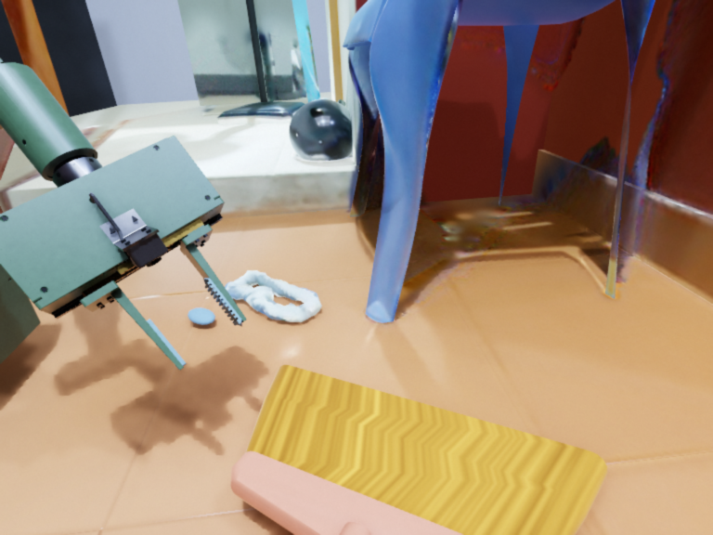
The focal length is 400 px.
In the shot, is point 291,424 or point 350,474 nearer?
point 350,474

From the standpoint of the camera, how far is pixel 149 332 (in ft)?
1.030

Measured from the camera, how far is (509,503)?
0.300 m

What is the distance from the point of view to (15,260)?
0.917 feet

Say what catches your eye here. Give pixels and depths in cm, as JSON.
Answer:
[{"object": "glossy black sphere", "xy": [318, 124], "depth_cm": 101.2}, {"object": "blue plastic chair", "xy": [391, 69], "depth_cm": 44.6}]

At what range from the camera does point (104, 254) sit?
0.303 meters

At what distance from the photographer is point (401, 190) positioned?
0.538m

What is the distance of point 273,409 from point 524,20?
64.0 centimetres

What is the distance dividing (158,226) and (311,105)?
820mm

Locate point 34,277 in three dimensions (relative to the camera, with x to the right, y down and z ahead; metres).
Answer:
(-0.225, 0.007, 0.282)

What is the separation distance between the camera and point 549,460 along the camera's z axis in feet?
1.110

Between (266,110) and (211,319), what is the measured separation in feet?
4.671

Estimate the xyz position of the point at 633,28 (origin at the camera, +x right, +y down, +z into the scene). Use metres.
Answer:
(0.340, -0.293, 0.494)

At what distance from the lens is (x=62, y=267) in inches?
11.44

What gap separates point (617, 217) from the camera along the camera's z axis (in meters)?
0.584

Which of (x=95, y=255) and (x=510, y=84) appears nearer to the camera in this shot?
(x=95, y=255)

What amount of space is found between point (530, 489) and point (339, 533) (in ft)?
0.493

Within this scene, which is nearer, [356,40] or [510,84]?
[356,40]
